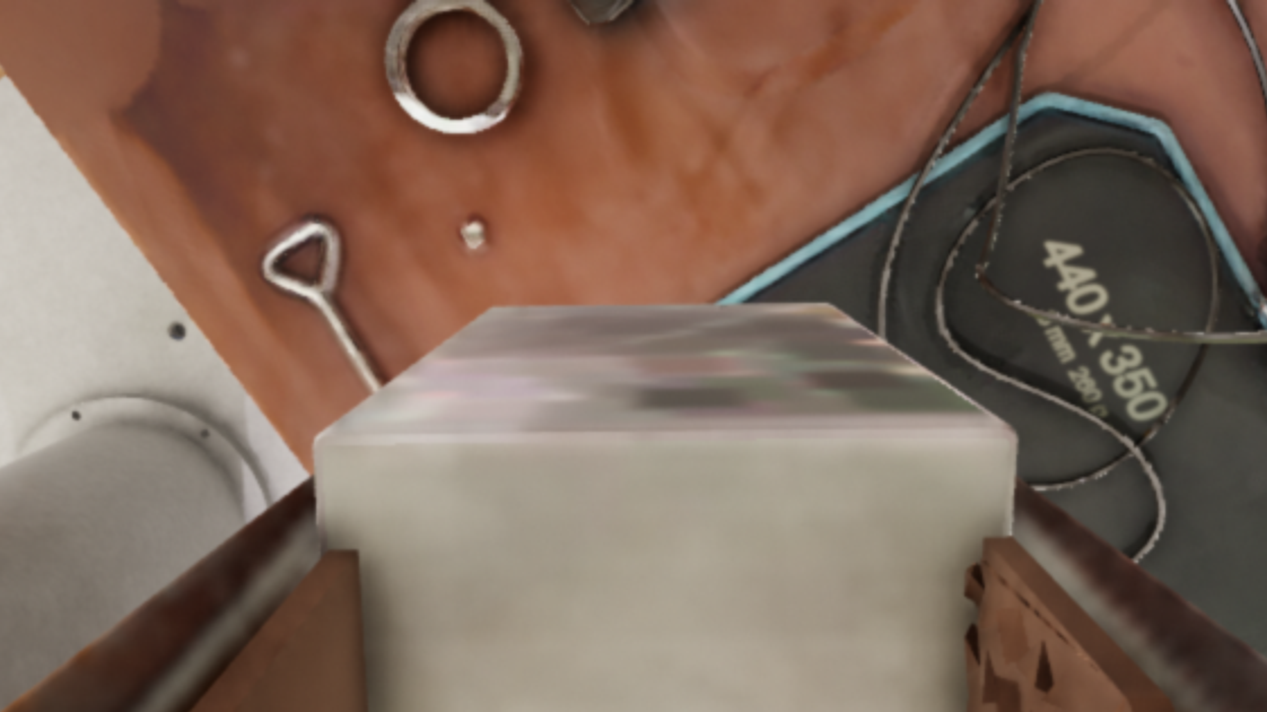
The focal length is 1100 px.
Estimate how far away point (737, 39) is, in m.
0.371
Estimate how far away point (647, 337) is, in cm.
11.3
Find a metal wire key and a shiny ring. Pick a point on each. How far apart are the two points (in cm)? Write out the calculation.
Metal wire key: at (326, 242), depth ≈ 38.3 cm
Shiny ring: at (484, 10), depth ≈ 35.8 cm
Offset in the image plane ≈ 9.3 cm
Depth offset = 38.3 − 35.8 = 2.5 cm
Straight-line distance = √(offset in the image plane² + depth offset²) = √(9.3² + 2.5²) = 9.6 cm
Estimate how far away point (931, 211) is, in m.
0.379
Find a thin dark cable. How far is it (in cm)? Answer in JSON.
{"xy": [1012, 109], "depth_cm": 35.7}
